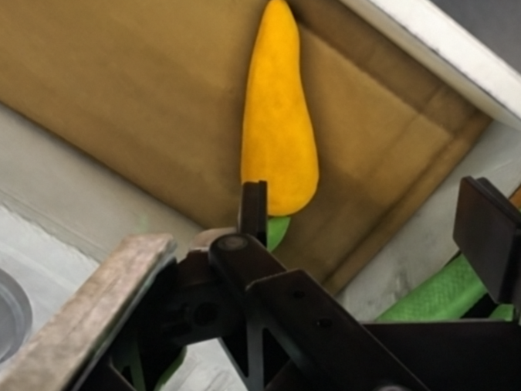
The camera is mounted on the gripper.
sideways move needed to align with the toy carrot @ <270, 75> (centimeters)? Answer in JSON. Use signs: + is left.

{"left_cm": 2.7}

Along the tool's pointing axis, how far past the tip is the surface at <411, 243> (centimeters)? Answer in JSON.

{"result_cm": 8.9}

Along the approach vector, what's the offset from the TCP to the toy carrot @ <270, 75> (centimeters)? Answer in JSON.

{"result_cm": 10.6}

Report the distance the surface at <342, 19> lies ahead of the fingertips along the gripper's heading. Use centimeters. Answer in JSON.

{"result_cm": 12.9}

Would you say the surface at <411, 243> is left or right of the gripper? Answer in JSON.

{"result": "right"}

